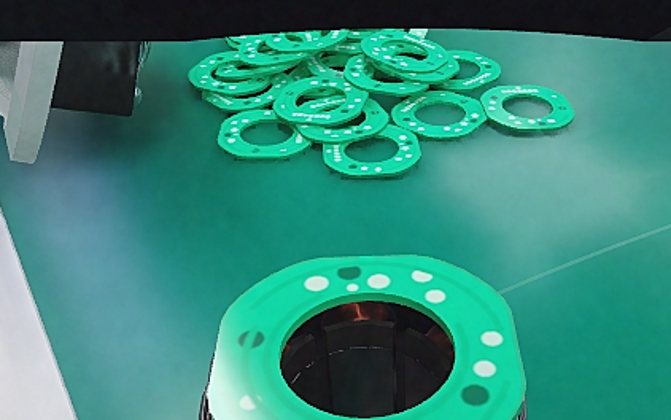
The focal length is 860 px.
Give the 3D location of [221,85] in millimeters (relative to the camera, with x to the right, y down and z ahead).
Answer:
(-52, -57, 408)

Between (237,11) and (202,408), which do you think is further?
(202,408)

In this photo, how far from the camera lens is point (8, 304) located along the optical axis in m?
0.29

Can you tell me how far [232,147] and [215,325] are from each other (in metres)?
0.11

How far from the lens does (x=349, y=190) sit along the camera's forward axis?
0.34 m

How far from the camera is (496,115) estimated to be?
37.8 centimetres

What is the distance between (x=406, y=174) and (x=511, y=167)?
0.142 ft

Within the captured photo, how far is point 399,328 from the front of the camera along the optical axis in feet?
0.44

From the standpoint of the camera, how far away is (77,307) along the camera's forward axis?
29.3cm

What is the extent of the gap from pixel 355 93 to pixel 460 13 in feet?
1.24

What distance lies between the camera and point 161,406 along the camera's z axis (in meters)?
0.26

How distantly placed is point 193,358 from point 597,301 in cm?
13.2

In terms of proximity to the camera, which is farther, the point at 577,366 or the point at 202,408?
the point at 577,366

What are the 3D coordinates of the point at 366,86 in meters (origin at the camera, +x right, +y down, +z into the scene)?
(0.014, -0.055, 0.392)

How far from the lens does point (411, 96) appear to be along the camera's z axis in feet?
1.31

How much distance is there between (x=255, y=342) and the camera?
116mm

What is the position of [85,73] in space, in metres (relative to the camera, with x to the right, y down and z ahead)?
(-0.093, -0.051, 0.335)

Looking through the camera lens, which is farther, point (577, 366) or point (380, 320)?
point (577, 366)

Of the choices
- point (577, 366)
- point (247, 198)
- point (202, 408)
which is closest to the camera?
point (202, 408)

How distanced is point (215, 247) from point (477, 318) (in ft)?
0.69

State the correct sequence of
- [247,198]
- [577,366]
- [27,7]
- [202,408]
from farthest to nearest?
[247,198]
[577,366]
[202,408]
[27,7]

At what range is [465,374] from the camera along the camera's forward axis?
0.358 feet

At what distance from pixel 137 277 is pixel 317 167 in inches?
3.56
